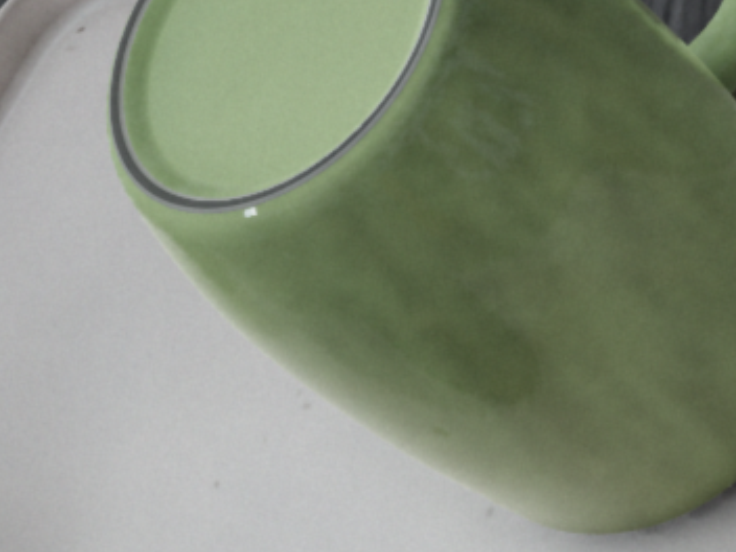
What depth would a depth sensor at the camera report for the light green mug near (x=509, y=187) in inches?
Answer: 6.9
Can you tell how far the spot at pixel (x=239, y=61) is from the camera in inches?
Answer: 7.6
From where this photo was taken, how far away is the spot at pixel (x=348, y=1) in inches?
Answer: 7.3
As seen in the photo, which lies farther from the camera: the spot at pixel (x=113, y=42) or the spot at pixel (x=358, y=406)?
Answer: spot at pixel (x=113, y=42)
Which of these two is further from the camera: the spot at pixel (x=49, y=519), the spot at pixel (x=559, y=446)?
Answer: spot at pixel (x=49, y=519)
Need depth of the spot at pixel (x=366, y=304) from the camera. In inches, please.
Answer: 7.2
